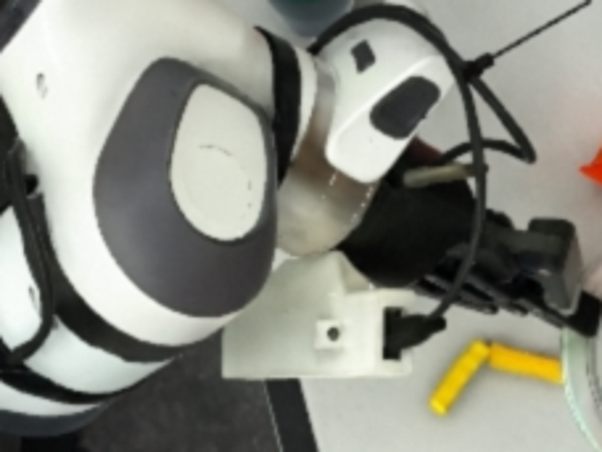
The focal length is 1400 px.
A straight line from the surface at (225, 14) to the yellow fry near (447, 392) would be 35.4 cm long.
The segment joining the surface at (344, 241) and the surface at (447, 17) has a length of 36.2 cm.
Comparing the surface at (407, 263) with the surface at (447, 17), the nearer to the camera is the surface at (407, 263).
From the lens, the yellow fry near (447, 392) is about 87.8 cm away.
